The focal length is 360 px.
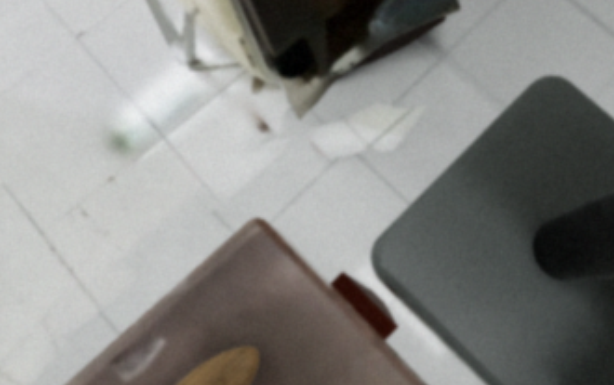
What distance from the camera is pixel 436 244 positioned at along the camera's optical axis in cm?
66.0

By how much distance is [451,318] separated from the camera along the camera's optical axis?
0.61 m

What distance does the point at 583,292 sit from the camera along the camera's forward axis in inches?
22.30

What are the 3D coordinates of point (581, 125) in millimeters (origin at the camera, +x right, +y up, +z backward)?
(580, 135, -664)

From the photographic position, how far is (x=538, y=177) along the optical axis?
65.2cm

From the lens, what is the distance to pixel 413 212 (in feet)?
2.26

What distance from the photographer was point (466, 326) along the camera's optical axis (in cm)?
60.0

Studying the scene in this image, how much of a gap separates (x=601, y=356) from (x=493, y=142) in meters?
0.47

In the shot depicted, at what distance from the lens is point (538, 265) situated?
60.0 cm

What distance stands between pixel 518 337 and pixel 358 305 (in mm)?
594

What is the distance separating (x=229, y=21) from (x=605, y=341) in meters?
0.98

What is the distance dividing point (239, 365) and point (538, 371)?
2.192 feet

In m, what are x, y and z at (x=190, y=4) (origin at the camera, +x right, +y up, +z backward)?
(-0.235, 0.413, -0.999)

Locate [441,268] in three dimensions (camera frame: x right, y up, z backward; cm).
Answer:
(27.6, -15.6, -64.3)

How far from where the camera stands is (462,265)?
636 millimetres

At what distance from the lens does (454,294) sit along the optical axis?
62.3 centimetres

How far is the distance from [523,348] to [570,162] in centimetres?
38.9
